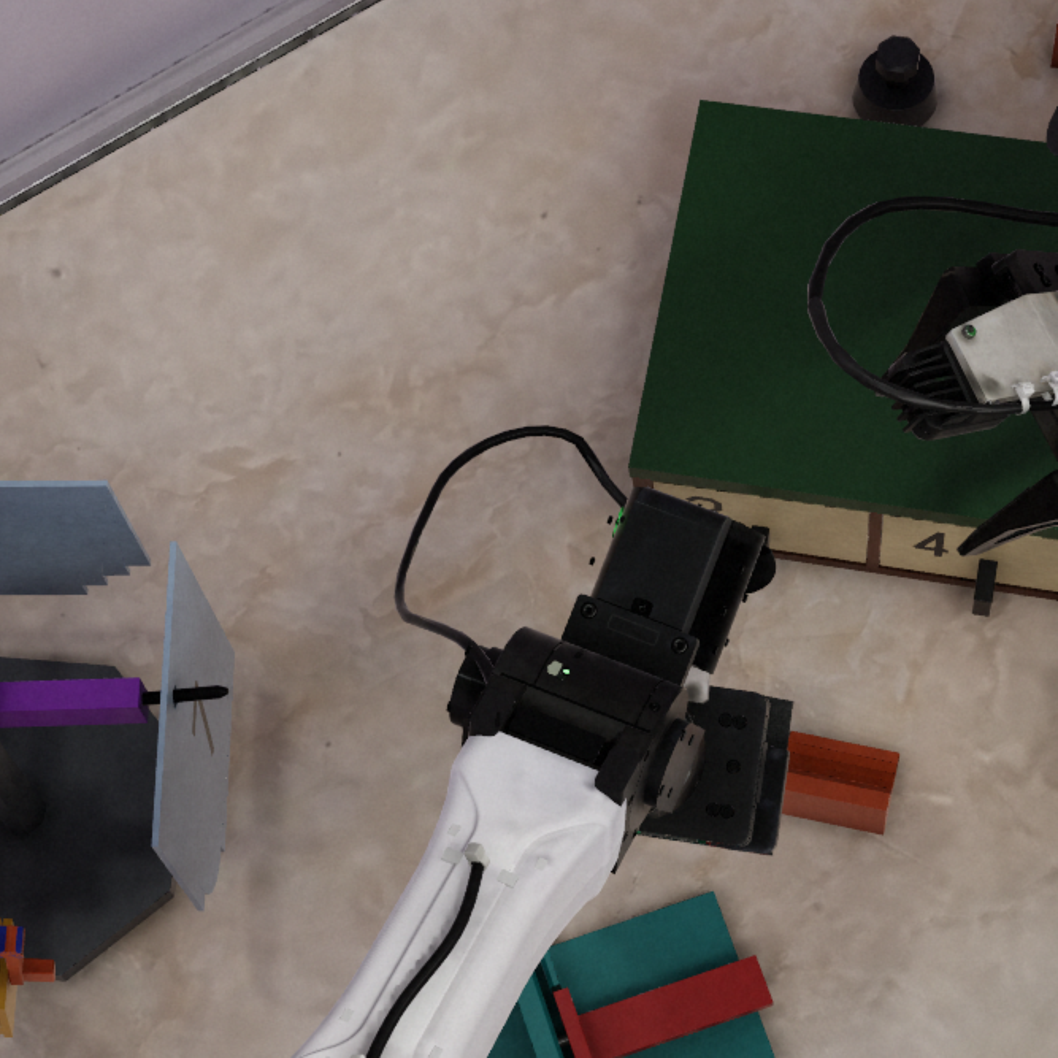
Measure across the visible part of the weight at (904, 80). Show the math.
Real size ≈ 4.1 cm
Endpoints: (858, 75), (935, 84)
Size in pixels = sqrt((935 - 858)^2 + (84 - 75)^2) = 78 px
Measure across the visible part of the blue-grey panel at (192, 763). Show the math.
Real size ≈ 14.3 cm
Endpoints: (185, 892), (203, 593)
Size in pixels = sqrt((203 - 185)^2 + (892 - 593)^2) = 300 px
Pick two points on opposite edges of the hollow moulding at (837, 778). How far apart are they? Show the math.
Real size ≈ 4.1 cm
Endpoints: (828, 822), (845, 742)
Size in pixels = sqrt((845 - 828)^2 + (822 - 742)^2) = 82 px
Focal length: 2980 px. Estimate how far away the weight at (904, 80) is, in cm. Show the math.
Depth = focal length * real size / size in pixels = 2980 * 4.1 / 78 = 156.6 cm
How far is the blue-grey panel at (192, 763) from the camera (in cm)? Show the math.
Depth = focal length * real size / size in pixels = 2980 * 14.3 / 300 = 142.0 cm
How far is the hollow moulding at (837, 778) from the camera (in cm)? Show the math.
Depth = focal length * real size / size in pixels = 2980 * 4.1 / 82 = 149.0 cm
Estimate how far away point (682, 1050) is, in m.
1.40
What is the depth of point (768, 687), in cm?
148.0
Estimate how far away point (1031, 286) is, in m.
1.25
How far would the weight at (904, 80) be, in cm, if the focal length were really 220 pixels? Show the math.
Depth = focal length * real size / size in pixels = 220 * 4.1 / 78 = 11.6 cm
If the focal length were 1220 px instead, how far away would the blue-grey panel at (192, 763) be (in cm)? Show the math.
Depth = focal length * real size / size in pixels = 1220 * 14.3 / 300 = 58.2 cm
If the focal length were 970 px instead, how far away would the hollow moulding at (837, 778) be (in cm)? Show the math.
Depth = focal length * real size / size in pixels = 970 * 4.1 / 82 = 48.5 cm
